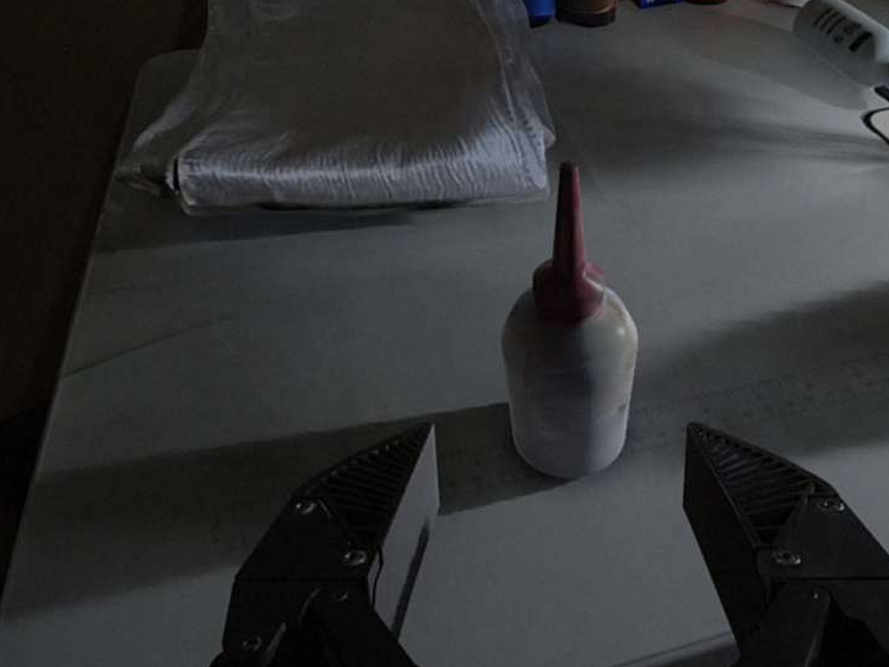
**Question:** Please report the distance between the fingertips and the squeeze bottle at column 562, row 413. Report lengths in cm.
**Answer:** 3.3

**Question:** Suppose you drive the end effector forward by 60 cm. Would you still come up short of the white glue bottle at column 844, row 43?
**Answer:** no

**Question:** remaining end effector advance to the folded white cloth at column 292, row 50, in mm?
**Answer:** 286

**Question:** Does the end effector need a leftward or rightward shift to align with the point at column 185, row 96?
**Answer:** left

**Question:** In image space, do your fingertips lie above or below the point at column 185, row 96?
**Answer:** below

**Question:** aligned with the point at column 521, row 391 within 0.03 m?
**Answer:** yes

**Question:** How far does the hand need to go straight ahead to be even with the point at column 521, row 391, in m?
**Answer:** 0.036

